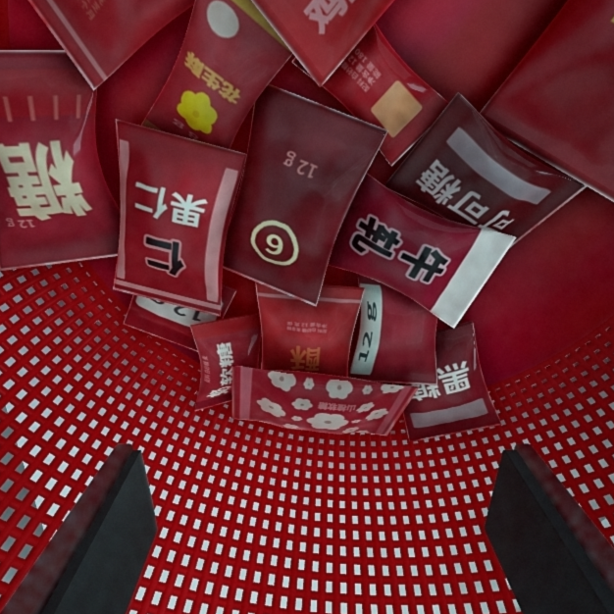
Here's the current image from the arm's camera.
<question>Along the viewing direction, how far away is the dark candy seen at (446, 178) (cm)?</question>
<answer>11.5 cm</answer>
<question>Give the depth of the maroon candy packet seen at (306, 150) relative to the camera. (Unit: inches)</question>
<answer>4.4 in</answer>
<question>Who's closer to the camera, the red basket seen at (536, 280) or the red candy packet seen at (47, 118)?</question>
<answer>the red candy packet</answer>
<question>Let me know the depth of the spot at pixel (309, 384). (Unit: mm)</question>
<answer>145 mm</answer>
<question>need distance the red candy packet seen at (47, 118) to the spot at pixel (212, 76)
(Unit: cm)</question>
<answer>5.1 cm</answer>
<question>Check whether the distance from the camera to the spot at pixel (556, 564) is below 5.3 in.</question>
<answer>yes</answer>
